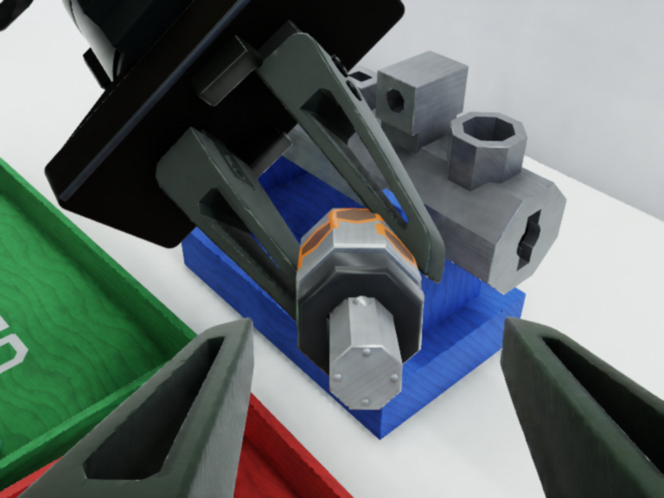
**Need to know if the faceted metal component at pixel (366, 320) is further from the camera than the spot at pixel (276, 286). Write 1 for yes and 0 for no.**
0

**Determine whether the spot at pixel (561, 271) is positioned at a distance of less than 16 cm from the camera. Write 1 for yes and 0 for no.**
0

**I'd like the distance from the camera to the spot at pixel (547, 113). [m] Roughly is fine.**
0.48 m.

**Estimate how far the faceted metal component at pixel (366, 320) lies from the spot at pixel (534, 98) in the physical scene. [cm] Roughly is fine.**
40 cm.

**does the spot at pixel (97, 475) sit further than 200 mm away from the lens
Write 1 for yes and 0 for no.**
0

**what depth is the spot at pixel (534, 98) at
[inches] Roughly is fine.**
19 in.

